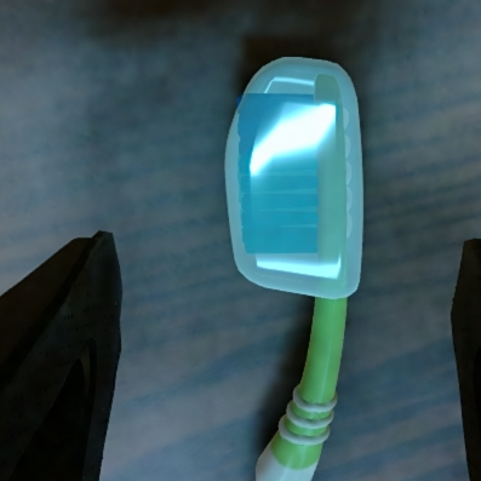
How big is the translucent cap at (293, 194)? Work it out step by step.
True size ≈ 3.8 cm
Opposite edges: (293, 57), (293, 292)
Apparent size = 292 − 57 = 235 px
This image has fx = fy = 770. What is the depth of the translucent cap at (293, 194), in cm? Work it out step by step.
Depth = focal length × true size ÷ apparent size = 770 × 3.8 ÷ 235 = 12.5 cm
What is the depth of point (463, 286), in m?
0.091
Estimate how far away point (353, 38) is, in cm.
13.2
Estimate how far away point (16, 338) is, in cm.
6.5
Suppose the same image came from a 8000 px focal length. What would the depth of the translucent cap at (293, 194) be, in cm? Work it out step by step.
Depth = focal length × true size ÷ apparent size = 8000 × 3.8 ÷ 235 = 129.4 cm
